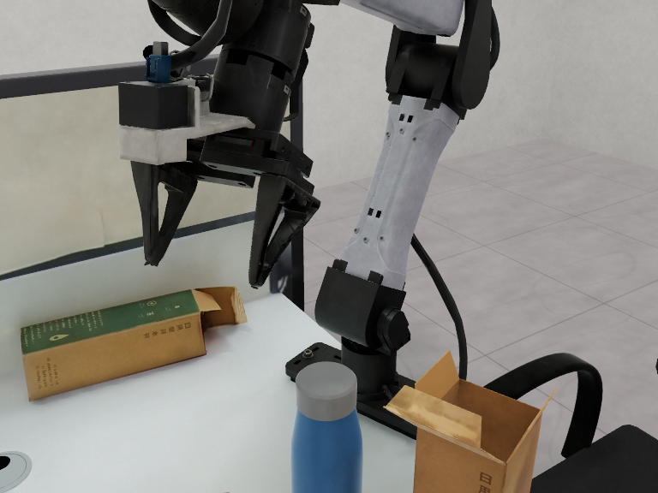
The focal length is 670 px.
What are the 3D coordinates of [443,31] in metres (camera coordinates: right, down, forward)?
(0.110, -0.208, 0.642)

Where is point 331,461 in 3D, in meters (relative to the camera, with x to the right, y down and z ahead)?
(0.002, 0.153, 0.473)

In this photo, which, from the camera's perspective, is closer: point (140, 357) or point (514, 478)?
point (514, 478)

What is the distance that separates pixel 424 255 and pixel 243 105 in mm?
332

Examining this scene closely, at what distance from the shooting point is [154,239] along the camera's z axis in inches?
18.97

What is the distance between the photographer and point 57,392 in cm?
76.9

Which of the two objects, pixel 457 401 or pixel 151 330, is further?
pixel 151 330

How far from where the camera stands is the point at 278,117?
1.558ft

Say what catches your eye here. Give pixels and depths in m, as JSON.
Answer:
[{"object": "open box", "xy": [146, 338], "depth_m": 0.795}, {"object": "water bottle", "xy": [328, 445], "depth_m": 0.470}, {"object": "brown cardboard box", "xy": [463, 413], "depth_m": 0.350}]

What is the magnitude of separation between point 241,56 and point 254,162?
0.090 m

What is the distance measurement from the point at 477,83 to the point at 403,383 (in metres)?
0.340

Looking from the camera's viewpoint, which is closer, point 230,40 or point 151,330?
point 230,40

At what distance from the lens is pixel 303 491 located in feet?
1.609

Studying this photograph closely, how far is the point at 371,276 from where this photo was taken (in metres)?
0.673

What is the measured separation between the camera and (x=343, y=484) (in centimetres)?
48.4

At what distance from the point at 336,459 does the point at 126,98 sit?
0.281 meters

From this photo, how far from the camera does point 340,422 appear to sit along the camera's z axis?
1.535 feet

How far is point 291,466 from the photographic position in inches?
19.55
